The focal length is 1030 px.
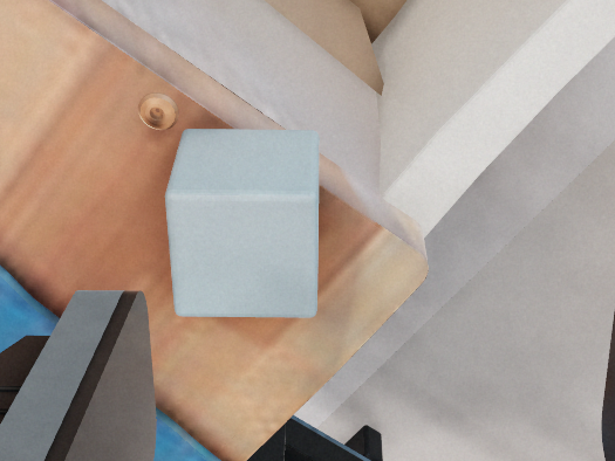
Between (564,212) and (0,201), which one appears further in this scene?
(564,212)

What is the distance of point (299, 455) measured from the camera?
0.75m

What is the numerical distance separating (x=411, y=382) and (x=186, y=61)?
2.382ft

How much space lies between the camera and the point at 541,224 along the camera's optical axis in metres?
0.80

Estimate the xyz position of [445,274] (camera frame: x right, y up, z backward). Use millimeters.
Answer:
(111, -35, -830)

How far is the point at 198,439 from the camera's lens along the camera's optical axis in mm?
220

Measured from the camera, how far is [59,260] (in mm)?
197

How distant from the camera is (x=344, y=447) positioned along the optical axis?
87.1cm

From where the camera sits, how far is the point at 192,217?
163 mm

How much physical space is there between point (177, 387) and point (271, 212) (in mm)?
65

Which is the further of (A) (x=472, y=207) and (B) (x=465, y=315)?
(B) (x=465, y=315)

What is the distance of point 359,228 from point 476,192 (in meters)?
0.61

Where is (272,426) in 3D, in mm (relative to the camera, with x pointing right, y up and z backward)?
(-7, -41, -218)

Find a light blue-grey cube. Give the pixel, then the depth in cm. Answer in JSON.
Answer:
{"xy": [247, 239], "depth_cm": 16.5}

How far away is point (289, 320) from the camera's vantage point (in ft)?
0.67

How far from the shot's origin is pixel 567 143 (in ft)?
2.52

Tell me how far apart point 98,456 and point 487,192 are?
718 mm
